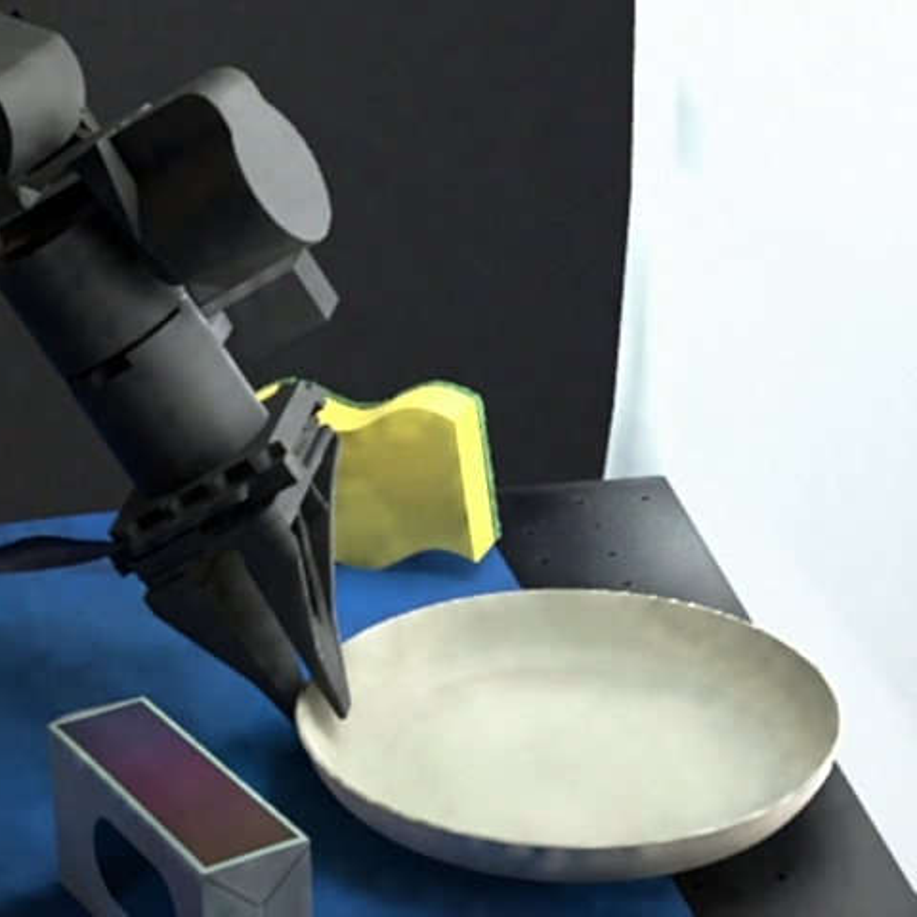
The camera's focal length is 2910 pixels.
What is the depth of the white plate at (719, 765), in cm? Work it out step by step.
Real size ≈ 19.7 cm
Edges: (300, 736), (842, 736)
Size in the image = 842 - 300 = 542 px
Distance = focal length · real size / size in the image = 2910 · 19.7 / 542 = 105.8 cm
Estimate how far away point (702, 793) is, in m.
1.049
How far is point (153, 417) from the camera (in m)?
1.066
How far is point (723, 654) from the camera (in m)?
1.124
